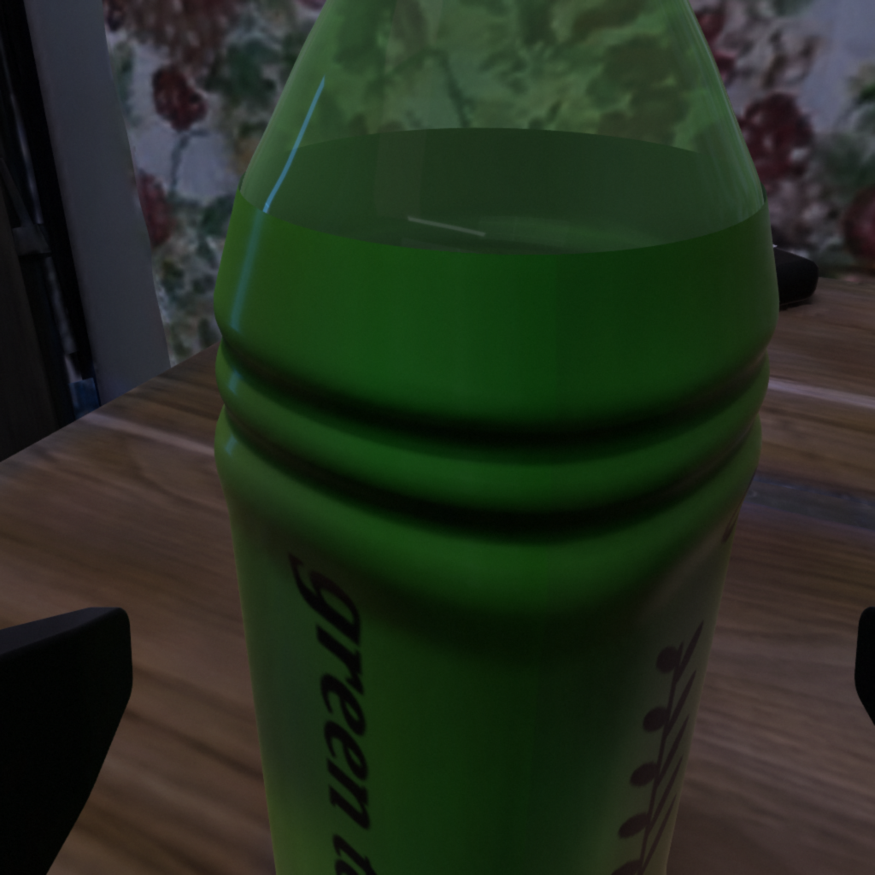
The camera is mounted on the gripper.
> How far is the spot at pixel 864,529 from the end effector fingertips in inches? Roughly is fine. Write numbers in words.
Ten inches
> How far is the spot at pixel 139,592 from the end effector fingertips in inches? Roughly is fine. Write numbers in words.
Eight inches
> How far is the spot at pixel 202,482 from the end effector fingertips in inches? Roughly is fine. Write numbers in words.
Ten inches
